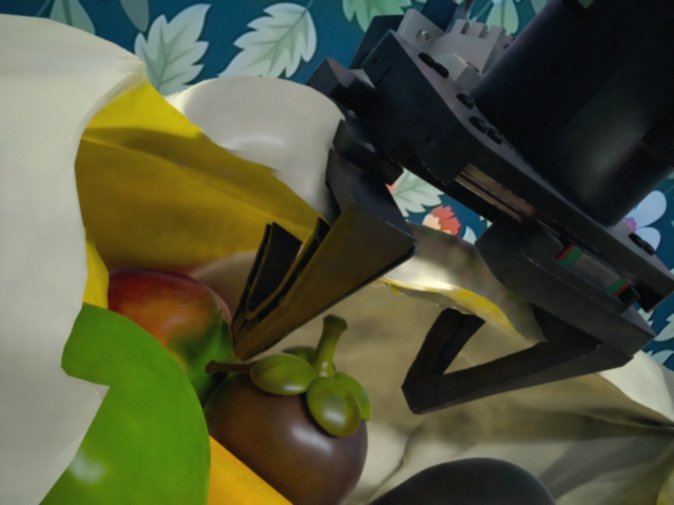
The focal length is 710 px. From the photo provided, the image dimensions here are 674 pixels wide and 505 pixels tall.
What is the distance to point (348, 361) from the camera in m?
0.316

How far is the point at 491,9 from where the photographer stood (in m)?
0.515

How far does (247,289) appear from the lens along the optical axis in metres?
0.225

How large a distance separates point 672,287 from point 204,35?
0.341m

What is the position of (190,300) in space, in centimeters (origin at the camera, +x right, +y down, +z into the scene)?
(-4.9, 1.6, 23.7)

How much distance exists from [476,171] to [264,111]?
53mm

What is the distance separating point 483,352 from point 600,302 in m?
0.101

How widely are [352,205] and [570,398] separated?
0.594 ft

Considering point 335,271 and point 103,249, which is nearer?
point 335,271

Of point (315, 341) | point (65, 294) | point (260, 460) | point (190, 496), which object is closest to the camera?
point (65, 294)

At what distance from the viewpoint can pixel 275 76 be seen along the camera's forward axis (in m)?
0.480

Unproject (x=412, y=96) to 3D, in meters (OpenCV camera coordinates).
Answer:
(0.019, -0.040, 0.181)

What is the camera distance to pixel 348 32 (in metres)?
0.487

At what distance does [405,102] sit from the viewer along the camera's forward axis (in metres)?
0.183

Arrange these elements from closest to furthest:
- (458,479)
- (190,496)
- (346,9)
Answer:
(190,496) → (458,479) → (346,9)

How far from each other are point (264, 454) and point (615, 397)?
0.497 feet

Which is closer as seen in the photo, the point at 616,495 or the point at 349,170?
the point at 349,170

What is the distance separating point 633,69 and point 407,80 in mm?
55

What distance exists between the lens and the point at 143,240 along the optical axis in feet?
0.815

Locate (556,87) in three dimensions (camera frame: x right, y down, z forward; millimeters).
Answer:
(56, -42, 179)

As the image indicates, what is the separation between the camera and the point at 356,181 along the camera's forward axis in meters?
0.176

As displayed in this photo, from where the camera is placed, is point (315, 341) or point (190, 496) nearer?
point (190, 496)

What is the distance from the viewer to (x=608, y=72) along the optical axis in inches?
6.81
